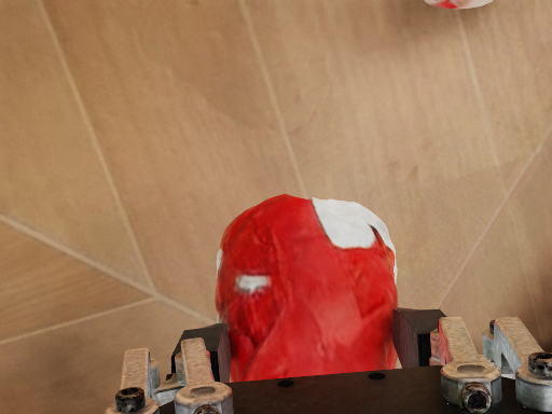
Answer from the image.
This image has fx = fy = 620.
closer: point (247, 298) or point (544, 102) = point (247, 298)
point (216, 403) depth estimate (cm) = 11.5
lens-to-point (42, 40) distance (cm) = 46.1
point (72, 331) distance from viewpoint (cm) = 51.6
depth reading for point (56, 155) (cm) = 48.1
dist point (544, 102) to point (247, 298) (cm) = 33.0
